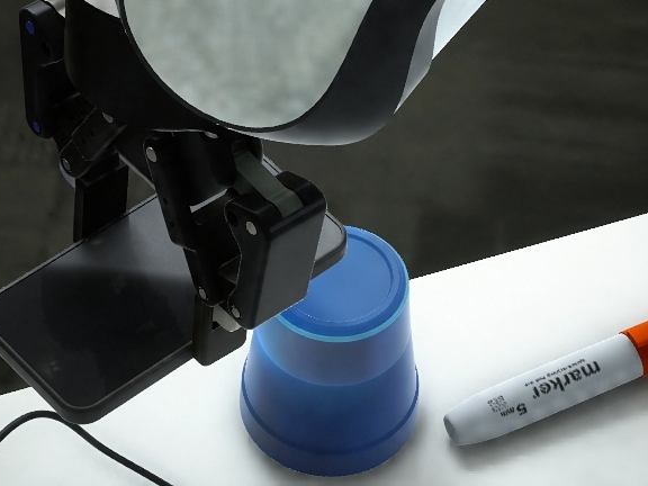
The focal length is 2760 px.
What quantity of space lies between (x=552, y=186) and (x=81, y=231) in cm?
102.0

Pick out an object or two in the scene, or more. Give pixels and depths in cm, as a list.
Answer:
- black usb cable [3, 432]: 105.1 cm

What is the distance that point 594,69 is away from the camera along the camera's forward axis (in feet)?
6.917

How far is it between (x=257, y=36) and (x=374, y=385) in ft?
1.262

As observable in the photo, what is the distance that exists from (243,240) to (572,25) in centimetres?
122.1

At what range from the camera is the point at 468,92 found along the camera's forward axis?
2089mm

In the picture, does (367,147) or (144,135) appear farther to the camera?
(367,147)

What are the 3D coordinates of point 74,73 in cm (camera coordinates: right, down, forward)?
(-8.5, -5.7, 93.8)

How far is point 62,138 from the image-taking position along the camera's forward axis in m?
1.031

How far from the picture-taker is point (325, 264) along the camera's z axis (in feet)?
3.447

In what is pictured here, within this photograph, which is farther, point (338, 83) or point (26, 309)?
point (26, 309)

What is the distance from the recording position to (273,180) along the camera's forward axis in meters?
0.947

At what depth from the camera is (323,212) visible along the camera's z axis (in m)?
0.947

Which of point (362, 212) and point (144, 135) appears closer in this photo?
point (144, 135)

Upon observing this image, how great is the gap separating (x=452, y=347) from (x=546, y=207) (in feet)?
2.811

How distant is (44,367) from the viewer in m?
1.012

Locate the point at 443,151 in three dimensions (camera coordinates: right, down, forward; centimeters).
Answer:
(8.9, -6.8, 205.2)

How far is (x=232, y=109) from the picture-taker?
75.2 centimetres
